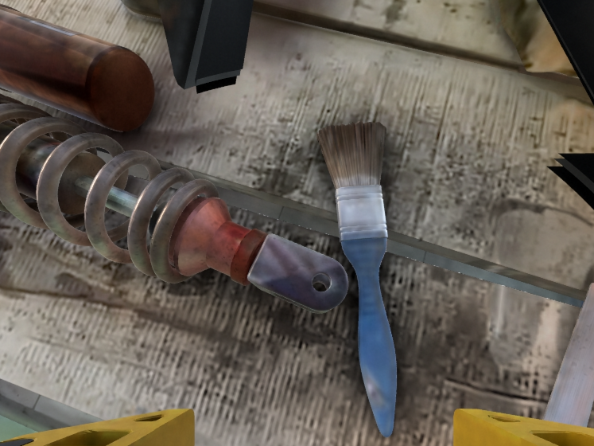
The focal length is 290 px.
Q1. By how much, and which way, is the grey shock absorber seen at (2, 172) off to the side of the gripper?
A1. Approximately 143 mm to the left.

Q2. my fingertips and the blue handled paint brush seen at (361, 211), less than 160 mm apart? Answer yes or no.
A2. yes

Q3. am i left of the brown handled knife seen at (561, 408)
Answer yes or no.
A3. yes

Q4. Which way is the spot at (13, 101) from the fingertips, left or right, and how far?
A4. Around 170 mm to the left.

Q5. Question for the scene: gripper goes 100 mm ahead in its facing direction — is the spot at (108, 246) still beyond it? Answer yes or no.
A5. no

Q6. Which ways, and how much each, should the gripper shift so its fingertips land on the spot at (99, 50)?
A6. 119 mm to the left, 153 mm up and 81 mm forward in the hand's frame.

Q7. I'm aiming for the spot at (108, 246): left or right from here?
A7. Should be left.

Q8. How deep is the brown handled knife seen at (561, 408) relative to the fingertips, in the gripper's pointing direction?
A8. Around 62 mm to go.

